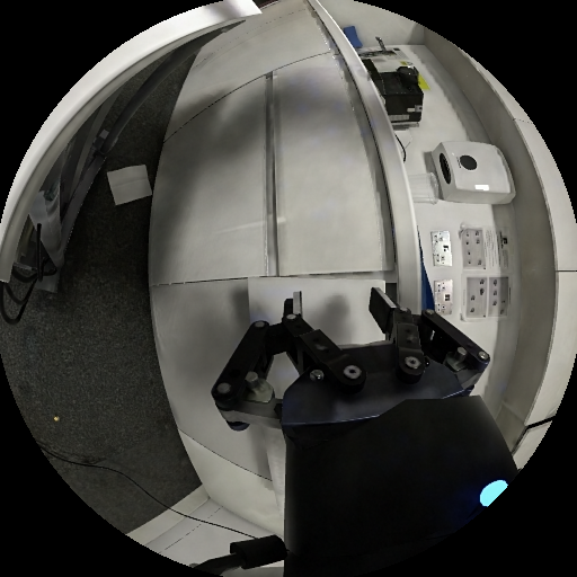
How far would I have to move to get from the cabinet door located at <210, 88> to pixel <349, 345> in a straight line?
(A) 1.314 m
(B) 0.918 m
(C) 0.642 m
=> B
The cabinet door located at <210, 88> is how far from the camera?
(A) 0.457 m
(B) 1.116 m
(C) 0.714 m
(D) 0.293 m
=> A
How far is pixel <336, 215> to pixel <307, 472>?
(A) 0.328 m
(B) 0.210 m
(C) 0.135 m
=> A
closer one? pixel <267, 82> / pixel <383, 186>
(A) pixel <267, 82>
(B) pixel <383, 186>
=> B
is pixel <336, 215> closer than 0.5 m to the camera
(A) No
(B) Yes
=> B
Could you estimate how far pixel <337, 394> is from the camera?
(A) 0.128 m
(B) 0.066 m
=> B
